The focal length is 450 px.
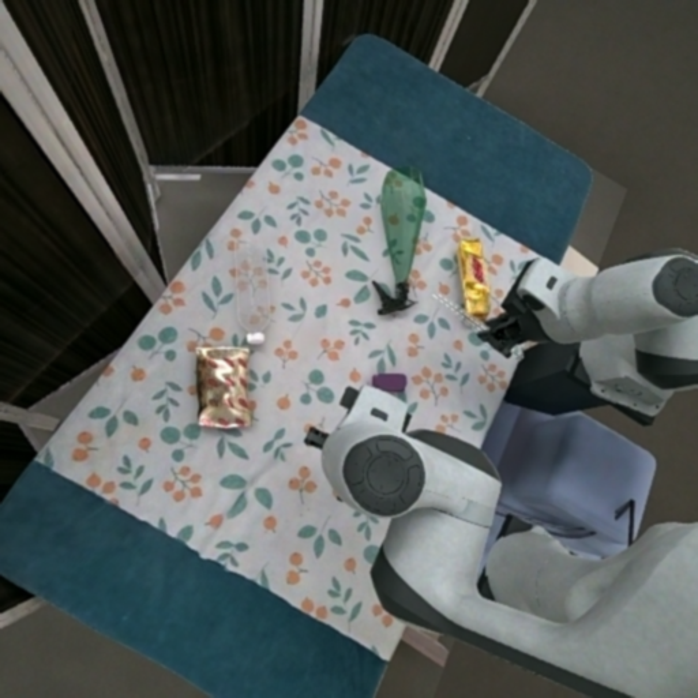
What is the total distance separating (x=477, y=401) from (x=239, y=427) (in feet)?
1.599

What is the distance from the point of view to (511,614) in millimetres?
373

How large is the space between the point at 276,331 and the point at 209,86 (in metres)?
0.799

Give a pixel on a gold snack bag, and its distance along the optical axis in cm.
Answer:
(224, 400), 81.8 cm

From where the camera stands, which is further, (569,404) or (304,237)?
(569,404)

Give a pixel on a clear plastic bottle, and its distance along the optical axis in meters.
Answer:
(255,261), 0.880 meters

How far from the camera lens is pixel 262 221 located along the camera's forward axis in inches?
38.19

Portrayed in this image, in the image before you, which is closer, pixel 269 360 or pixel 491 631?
pixel 491 631

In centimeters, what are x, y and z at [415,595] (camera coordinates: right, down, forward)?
(6.0, 22.3, 41.1)

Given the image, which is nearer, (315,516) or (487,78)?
(315,516)

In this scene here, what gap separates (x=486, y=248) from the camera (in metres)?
1.051

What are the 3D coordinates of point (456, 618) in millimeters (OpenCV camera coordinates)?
(92, 232, 391)

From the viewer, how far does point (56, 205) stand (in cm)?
77.3

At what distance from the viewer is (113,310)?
115.8cm

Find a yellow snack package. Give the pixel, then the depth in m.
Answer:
(469, 269), 0.971 m

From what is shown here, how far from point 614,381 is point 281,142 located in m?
0.892

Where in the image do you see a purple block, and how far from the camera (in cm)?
(394, 386), 88.3 cm

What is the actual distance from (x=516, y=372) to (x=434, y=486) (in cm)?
94.5

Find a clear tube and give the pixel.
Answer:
[451, 307]

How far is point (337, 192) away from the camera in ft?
3.351

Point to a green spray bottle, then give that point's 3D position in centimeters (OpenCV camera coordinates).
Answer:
[404, 218], at (11.5, -27.1, 94.4)

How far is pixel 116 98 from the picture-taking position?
3.990 feet

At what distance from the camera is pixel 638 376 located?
909 millimetres
